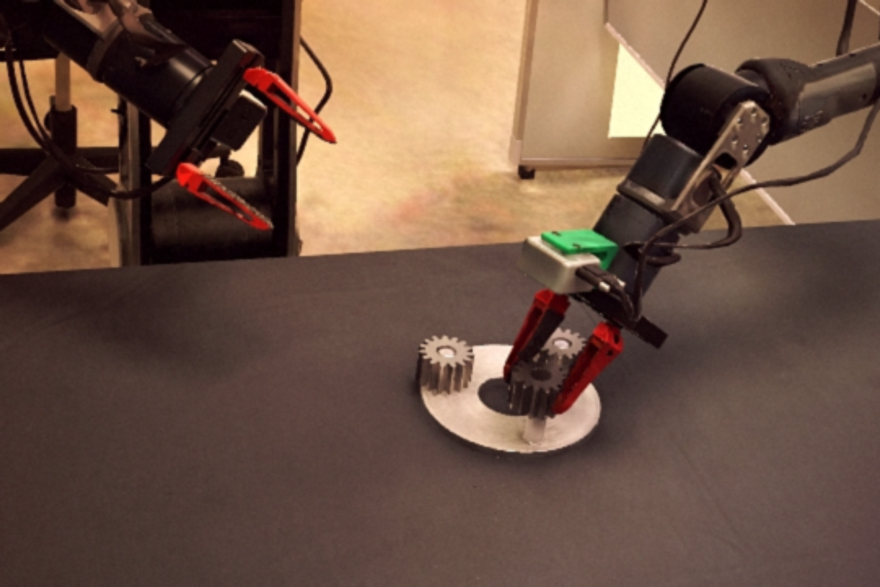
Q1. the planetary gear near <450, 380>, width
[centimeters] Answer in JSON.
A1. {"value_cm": 4.2}

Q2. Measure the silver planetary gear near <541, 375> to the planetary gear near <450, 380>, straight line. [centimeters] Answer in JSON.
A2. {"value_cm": 8.0}

